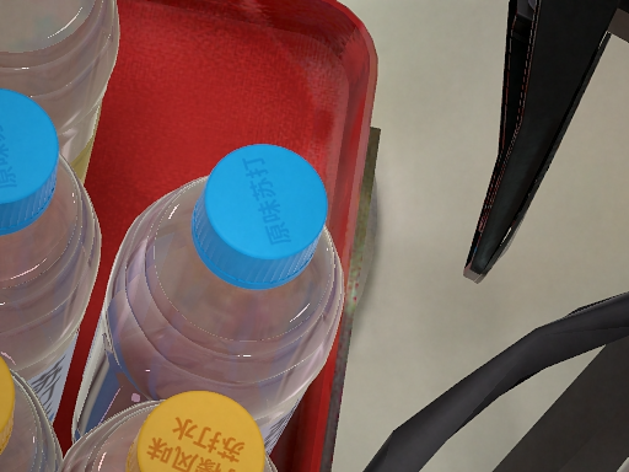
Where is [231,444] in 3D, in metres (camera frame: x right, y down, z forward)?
(-0.019, 0.048, 0.561)

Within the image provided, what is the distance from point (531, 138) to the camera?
0.536 metres

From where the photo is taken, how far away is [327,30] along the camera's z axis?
2.691ft

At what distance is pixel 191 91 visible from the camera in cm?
81.1

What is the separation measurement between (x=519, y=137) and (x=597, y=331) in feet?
0.584

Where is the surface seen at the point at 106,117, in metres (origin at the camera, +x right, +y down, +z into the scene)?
(-0.069, -0.039, 0.802)

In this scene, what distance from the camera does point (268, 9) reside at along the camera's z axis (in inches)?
32.16

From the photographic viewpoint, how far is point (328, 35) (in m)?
0.822

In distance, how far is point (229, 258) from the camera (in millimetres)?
578

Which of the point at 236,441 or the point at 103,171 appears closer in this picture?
the point at 236,441

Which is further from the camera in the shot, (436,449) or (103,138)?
(103,138)

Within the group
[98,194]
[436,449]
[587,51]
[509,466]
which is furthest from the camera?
[509,466]

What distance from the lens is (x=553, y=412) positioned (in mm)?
1302

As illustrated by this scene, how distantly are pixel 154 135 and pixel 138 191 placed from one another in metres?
0.021

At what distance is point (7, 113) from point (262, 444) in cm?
9.9

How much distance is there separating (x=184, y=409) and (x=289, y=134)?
261 mm

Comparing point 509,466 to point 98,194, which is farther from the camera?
point 509,466

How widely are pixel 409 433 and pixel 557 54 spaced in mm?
196

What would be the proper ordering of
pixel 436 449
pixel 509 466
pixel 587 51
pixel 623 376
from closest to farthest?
1. pixel 436 449
2. pixel 587 51
3. pixel 623 376
4. pixel 509 466

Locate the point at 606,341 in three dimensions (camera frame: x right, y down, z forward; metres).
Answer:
(0.044, 0.016, 0.363)

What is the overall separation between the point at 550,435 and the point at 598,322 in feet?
3.111

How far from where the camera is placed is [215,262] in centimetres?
58.5

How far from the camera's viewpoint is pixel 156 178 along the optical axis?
79.7cm
